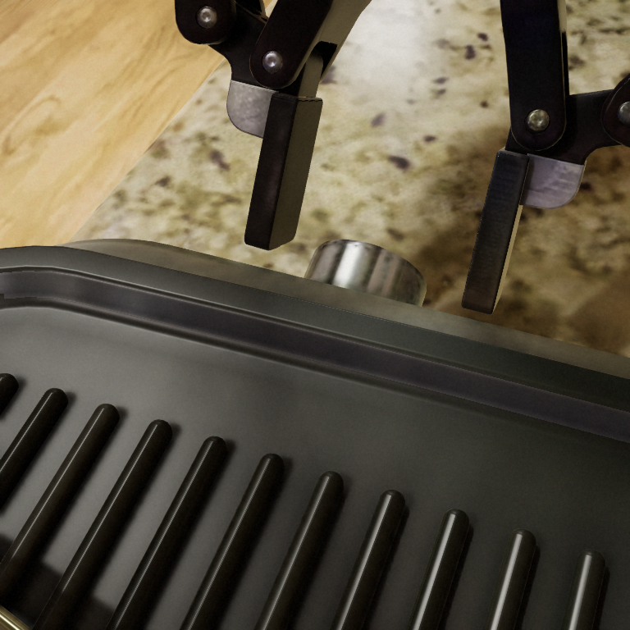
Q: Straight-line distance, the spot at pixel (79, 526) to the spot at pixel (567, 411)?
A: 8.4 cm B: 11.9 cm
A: A
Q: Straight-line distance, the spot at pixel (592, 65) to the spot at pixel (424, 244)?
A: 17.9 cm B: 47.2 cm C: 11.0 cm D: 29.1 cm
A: C
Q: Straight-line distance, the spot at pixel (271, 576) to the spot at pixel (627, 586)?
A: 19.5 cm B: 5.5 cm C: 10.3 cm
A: B
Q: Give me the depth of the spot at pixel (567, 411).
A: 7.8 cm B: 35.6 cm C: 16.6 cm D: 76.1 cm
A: C
